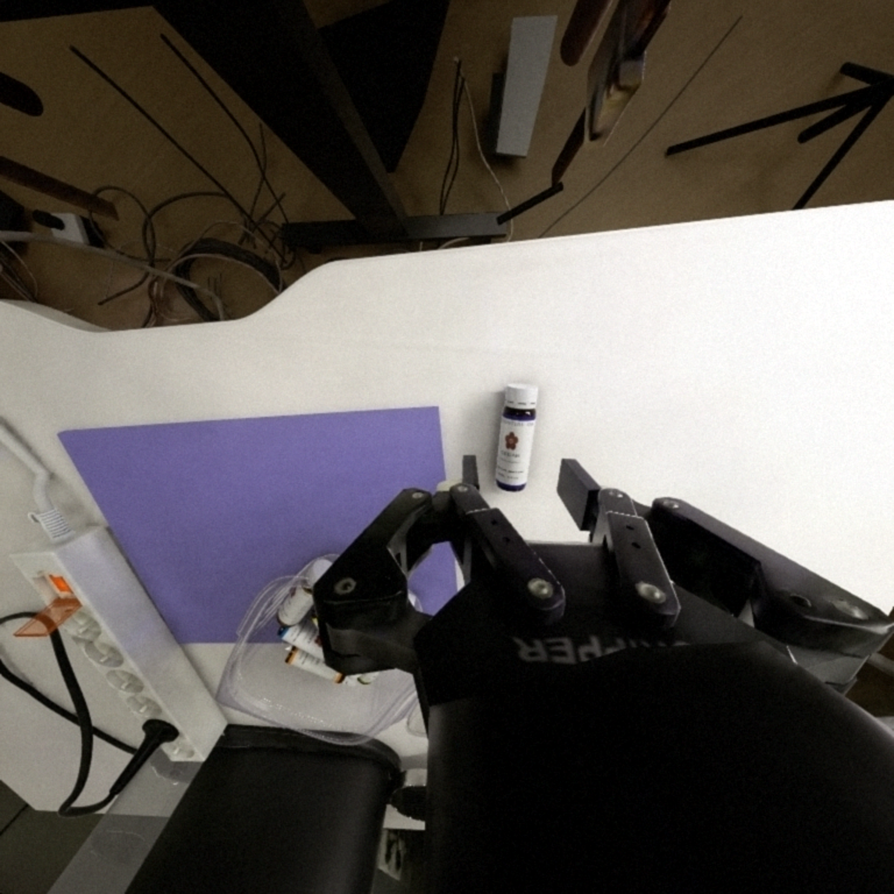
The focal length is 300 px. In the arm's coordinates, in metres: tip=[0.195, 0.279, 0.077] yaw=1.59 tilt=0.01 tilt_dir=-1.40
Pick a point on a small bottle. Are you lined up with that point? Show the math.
Small bottle: at (515, 461)
Spot straight below the gripper: (505, 442)
Error right in the picture ≈ 0.007 m
Error up in the picture ≈ -0.012 m
Picture right, in the arm's axes = (cos(yaw), sin(yaw)) = (cos(1.59), sin(1.59)) = (-0.019, 1.000)
Picture up, in the arm's axes = (-sin(yaw), cos(yaw)) = (-1.000, -0.019)
Move = error right * picture right + error up * picture up = 0.007 * (-0.019, 1.000) + (-0.012) * (-1.000, -0.019) = (0.012, 0.007) m
New position = tip + move = (0.195, 0.279) + (0.012, 0.007) = (0.207, 0.286) m
Length of the move = sqrt(0.012^2 + 0.007^2) = 0.014 m
Lined up (within 0.02 m)? 0.014 < 0.02, so yes
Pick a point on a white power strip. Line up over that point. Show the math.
White power strip: at (71, 559)
Spot straight below the gripper: (505, 442)
Error right in the picture ≈ -0.373 m
Error up in the picture ≈ -0.119 m
Picture right, in the arm's axes = (cos(yaw), sin(yaw)) = (cos(1.59), sin(1.59)) = (-0.019, 1.000)
Picture up, in the arm's axes = (-sin(yaw), cos(yaw)) = (-1.000, -0.019)
Move = error right * picture right + error up * picture up = -0.373 * (-0.019, 1.000) + (-0.119) * (-1.000, -0.019) = (0.126, -0.371) m
New position = tip + move = (0.195, 0.279) + (0.126, -0.371) = (0.321, -0.092) m
Length of the move = sqrt(0.126^2 + (-0.371)^2) = 0.392 m
Lined up already (within 0.02 m)? 0.392 >= 0.02, so no
